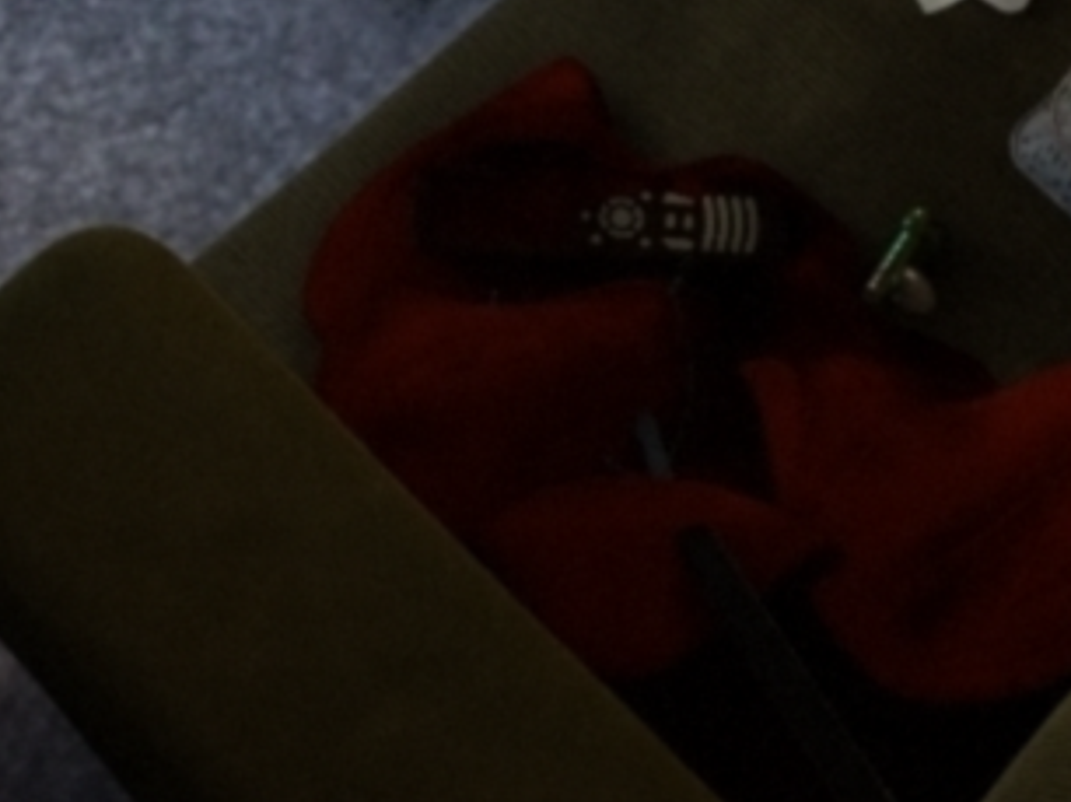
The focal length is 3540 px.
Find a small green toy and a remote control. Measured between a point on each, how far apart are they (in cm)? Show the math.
Small green toy: at (915, 225), depth ≈ 221.4 cm
Remote control: at (736, 222), depth ≈ 220.9 cm
Difference in the image plane ≈ 11.2 cm
Depth difference = 221.4 - 220.9 = 0.5 cm
Straight-line distance = √(difference in the image plane² + depth difference²) = √(11.2² + 0.5²) = 11.2 cm
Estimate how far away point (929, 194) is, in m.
2.267
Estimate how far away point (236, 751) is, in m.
1.813
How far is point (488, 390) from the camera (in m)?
2.066
